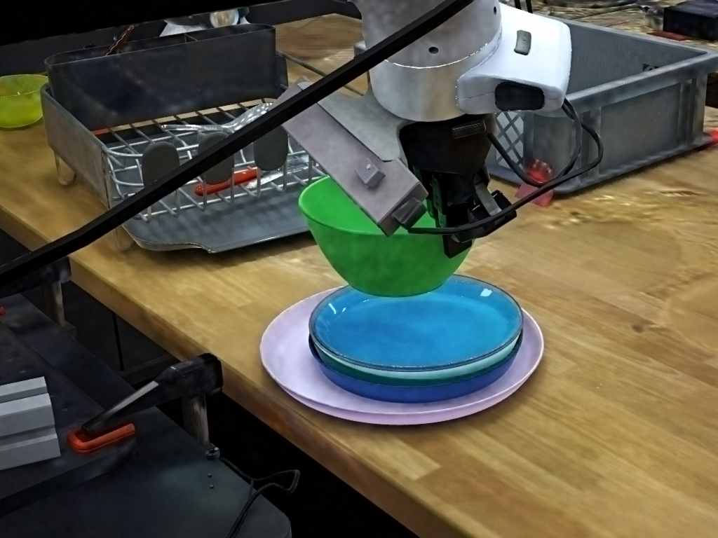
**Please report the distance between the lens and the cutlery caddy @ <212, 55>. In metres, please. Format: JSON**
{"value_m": 1.50}

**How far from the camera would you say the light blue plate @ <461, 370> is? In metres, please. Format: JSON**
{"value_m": 0.94}

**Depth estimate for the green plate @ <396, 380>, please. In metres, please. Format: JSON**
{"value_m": 0.93}

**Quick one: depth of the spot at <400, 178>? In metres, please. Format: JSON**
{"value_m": 0.72}

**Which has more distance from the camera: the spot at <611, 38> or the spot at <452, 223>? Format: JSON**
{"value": "spot at <611, 38>"}

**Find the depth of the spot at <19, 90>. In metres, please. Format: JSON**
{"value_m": 1.77}

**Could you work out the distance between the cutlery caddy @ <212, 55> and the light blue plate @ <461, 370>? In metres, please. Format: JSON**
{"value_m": 0.72}

